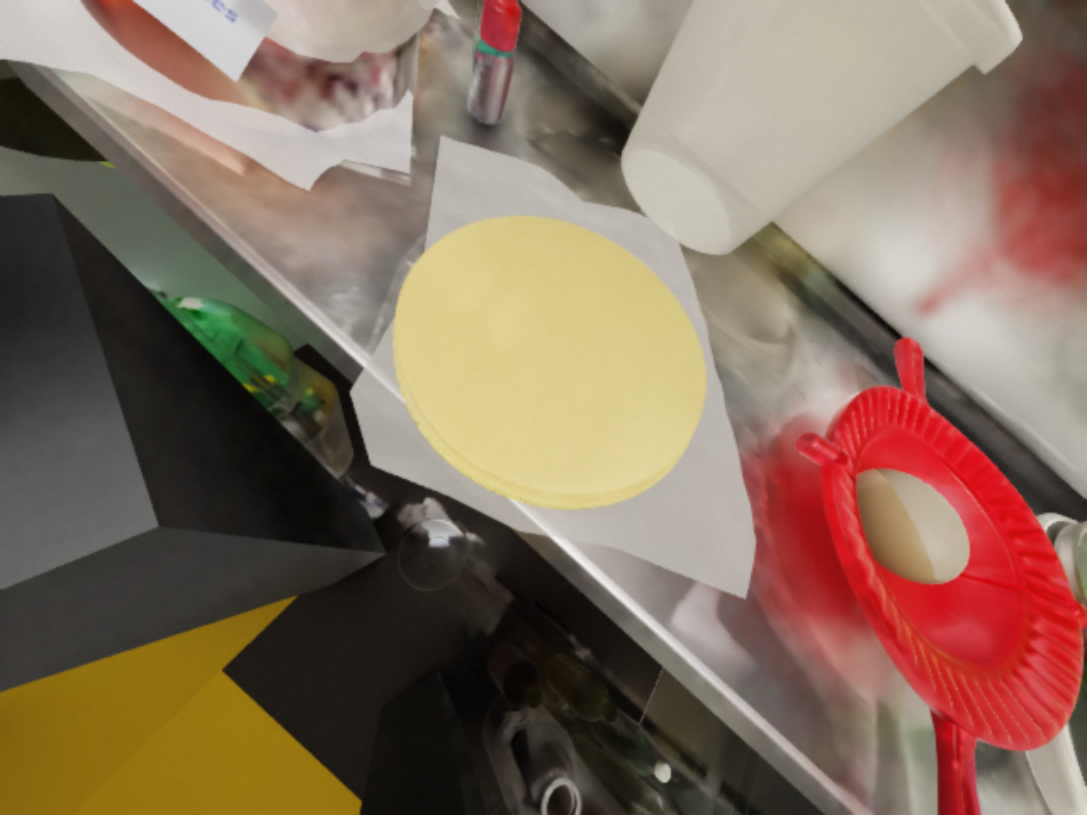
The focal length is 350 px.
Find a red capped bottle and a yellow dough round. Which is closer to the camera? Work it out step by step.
Red capped bottle: at (500, 73), depth ≈ 20.6 cm
Yellow dough round: at (500, 379), depth ≈ 14.6 cm
Comparison: 14.6 < 20.6
Closer to the camera: yellow dough round
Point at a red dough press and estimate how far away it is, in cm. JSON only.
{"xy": [984, 647], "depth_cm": 16.9}
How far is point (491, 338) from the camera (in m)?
0.153
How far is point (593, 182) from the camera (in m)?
0.248
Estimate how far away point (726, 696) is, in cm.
14.2
